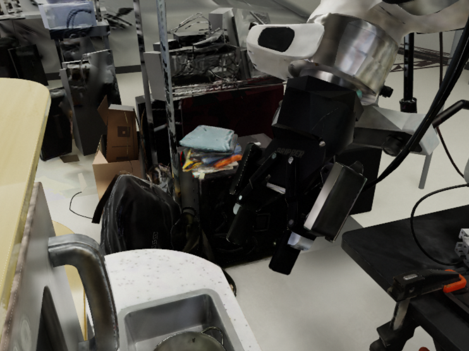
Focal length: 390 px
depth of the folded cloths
1.38 metres.
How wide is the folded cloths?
0.23 metres.
